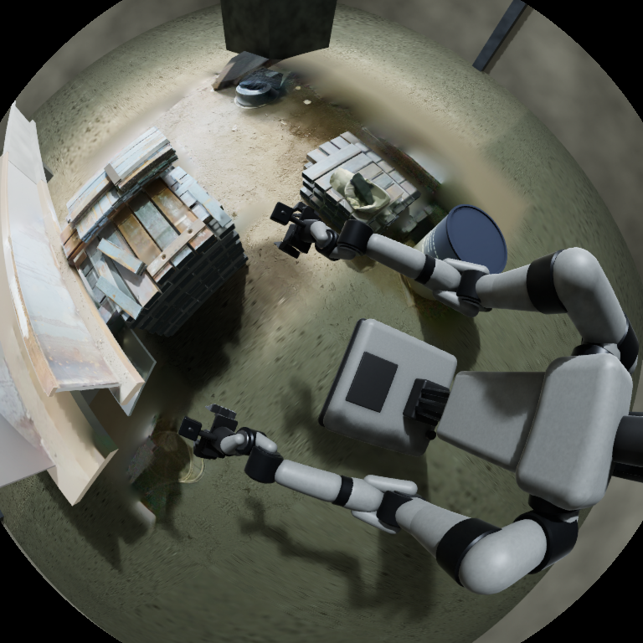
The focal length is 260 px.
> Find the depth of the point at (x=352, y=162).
1.088 m
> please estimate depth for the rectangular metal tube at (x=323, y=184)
1.049 m
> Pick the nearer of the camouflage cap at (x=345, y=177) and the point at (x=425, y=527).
The point at (x=425, y=527)
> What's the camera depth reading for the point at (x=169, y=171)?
0.775 m
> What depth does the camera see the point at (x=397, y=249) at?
0.490 m
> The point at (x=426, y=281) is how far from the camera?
0.505 m
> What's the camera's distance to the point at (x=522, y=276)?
0.312 m
